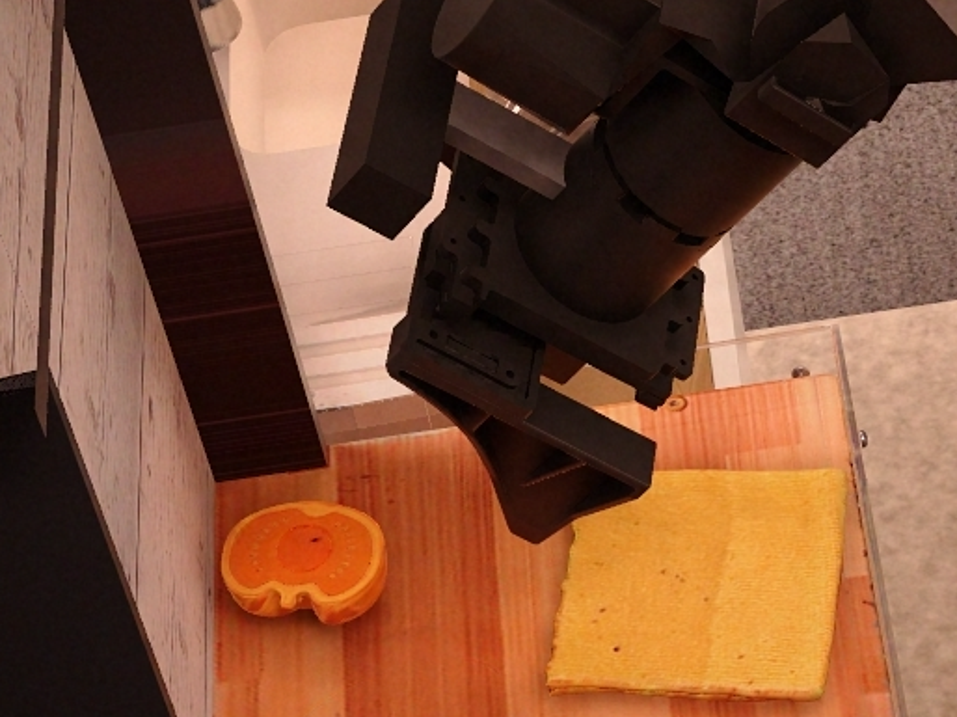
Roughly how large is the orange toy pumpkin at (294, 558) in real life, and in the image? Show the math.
True size ≈ 6.5 cm
Opposite edges: (223, 550), (387, 569)
Size in the image = sqrt((387 - 223)^2 + (569 - 550)^2) = 165 px
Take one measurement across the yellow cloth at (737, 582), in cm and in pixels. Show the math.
True size ≈ 10.4 cm
Opposite edges: (564, 577), (839, 586)
Size in the image = sqrt((839 - 564)^2 + (586 - 577)^2) = 275 px
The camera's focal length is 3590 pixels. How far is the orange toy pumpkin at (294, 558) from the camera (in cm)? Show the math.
Distance from the camera = focal length * true size / size in the image = 3590 * 6.5 / 165 = 141.4 cm
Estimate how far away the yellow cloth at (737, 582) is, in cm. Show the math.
Distance from the camera = focal length * true size / size in the image = 3590 * 10.4 / 275 = 135.8 cm
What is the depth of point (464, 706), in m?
1.327
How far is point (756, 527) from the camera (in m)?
1.355
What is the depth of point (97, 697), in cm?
99.0
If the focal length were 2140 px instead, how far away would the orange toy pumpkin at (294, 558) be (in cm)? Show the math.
Distance from the camera = focal length * true size / size in the image = 2140 * 6.5 / 165 = 84.3 cm
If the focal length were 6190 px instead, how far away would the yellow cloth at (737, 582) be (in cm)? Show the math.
Distance from the camera = focal length * true size / size in the image = 6190 * 10.4 / 275 = 234.1 cm
